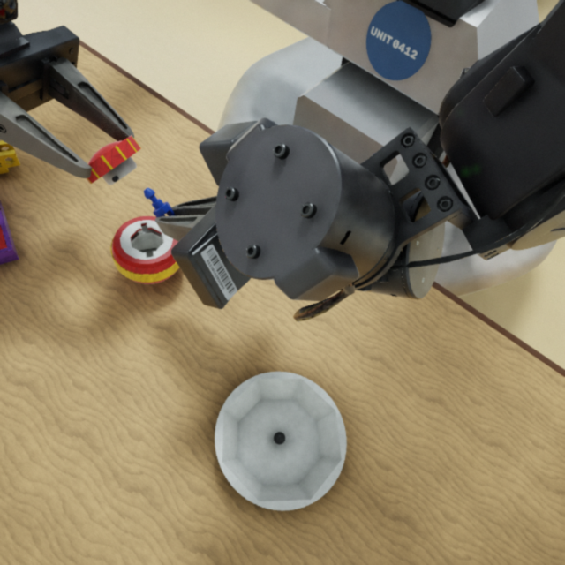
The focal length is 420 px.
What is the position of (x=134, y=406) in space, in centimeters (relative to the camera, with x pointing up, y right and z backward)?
(-10.1, -12.1, -34.1)

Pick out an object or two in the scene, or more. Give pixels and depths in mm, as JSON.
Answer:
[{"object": "blue rod", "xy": [162, 208], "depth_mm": 319}, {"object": "dish", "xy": [309, 469], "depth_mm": 329}, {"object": "red cap", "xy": [110, 156], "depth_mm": 289}]

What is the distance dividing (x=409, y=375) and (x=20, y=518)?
32.9 centimetres

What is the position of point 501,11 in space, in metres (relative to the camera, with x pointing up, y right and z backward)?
(0.276, 0.223, -0.423)

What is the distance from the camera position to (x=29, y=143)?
0.917 feet

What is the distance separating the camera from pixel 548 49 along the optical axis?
14.7 centimetres

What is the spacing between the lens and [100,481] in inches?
12.13

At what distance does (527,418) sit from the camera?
392mm

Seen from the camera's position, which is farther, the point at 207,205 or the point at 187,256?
the point at 207,205

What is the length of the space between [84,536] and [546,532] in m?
0.357

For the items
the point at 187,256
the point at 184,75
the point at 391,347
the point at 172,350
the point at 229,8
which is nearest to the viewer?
the point at 187,256

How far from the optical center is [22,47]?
282 mm

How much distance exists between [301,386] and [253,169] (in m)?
0.238

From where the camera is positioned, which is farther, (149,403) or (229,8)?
(229,8)

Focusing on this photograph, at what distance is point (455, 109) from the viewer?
0.183m

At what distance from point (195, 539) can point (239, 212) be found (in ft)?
0.843

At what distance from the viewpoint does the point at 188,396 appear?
0.352 meters

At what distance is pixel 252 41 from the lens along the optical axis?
123.6 centimetres
